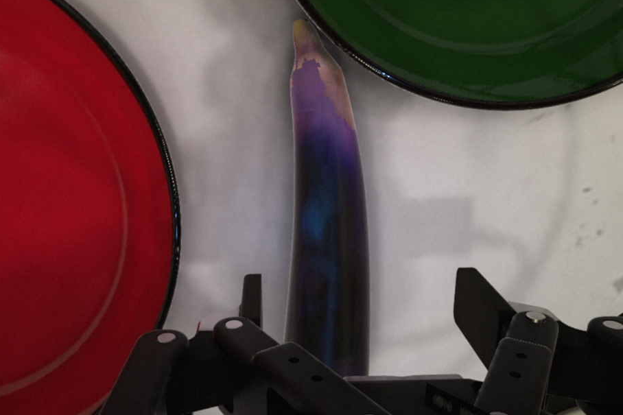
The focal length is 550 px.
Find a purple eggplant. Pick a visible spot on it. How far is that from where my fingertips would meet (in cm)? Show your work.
Where the fingertips would meet: at (355, 287), depth ~ 21.0 cm
Purple eggplant: at (321, 214), depth ~ 24.3 cm
Ahead = object depth - fingertip depth = 24.3 - 21.0 = 3.3 cm
Right of the fingertips ~ -1.0 cm
Down from the fingertips ~ -2.8 cm
Total distance = sqrt(ahead**2 + right**2 + down**2) = sqrt(3.3**2 + (-1.0)**2 + (-2.8)**2) = 4.4 cm
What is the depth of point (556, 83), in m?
0.24
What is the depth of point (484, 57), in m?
0.26
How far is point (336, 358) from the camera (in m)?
0.24
